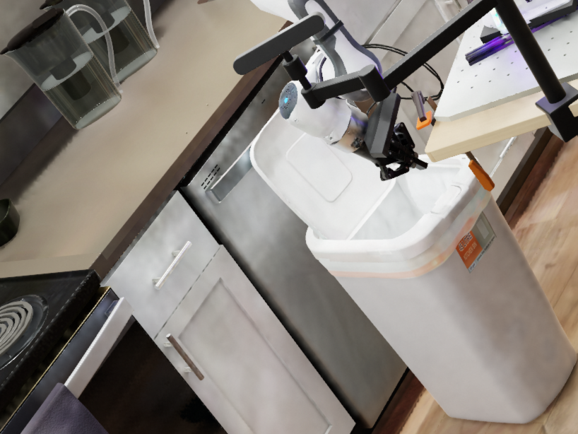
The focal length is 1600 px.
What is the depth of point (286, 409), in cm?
355.2
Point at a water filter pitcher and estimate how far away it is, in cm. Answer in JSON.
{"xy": [68, 68], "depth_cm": 372.5}
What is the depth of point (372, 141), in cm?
314.9
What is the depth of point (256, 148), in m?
3.459
